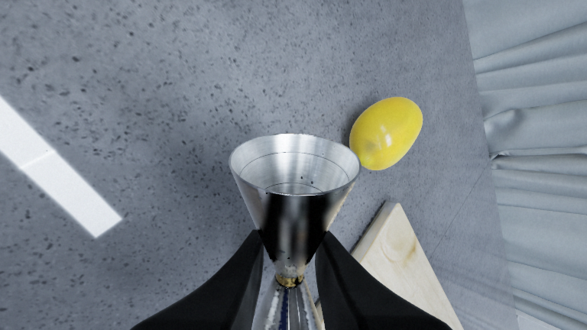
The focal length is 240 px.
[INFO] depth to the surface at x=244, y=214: 20 centimetres
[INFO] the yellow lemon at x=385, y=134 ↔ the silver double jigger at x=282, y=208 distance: 16 centimetres
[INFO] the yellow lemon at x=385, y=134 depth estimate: 21 centimetres
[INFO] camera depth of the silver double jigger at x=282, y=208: 7 centimetres
